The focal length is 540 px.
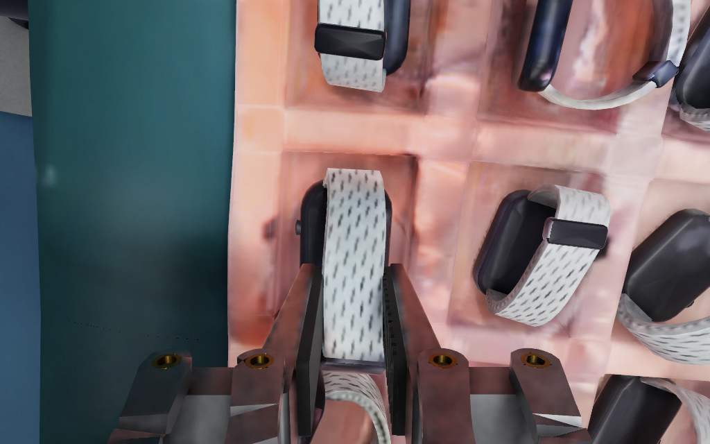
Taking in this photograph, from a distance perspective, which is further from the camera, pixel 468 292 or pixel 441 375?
pixel 468 292

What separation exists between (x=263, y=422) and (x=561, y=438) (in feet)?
0.164

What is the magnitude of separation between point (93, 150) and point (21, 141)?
0.888 m

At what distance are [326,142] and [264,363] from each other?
0.115 metres

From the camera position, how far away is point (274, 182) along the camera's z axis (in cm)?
21.6

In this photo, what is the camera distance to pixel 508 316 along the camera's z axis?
22.9 cm

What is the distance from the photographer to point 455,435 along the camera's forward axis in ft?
0.294

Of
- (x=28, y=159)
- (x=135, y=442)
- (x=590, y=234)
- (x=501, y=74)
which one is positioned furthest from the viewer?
(x=28, y=159)

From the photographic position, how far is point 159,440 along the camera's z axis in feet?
0.291

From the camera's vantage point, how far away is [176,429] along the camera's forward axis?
111 millimetres

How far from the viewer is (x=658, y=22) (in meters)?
0.198

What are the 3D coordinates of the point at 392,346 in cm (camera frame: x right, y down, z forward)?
(0.9, 3.0, 12.9)

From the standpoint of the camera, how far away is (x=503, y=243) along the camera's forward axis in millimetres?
243

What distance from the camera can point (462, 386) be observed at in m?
0.103

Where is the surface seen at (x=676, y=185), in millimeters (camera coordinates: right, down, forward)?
(146, -16, 244)

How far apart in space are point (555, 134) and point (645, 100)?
36mm

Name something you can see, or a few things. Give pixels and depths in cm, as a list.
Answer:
- watch [574, 227]: 19.6 cm

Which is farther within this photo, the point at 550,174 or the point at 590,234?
the point at 550,174
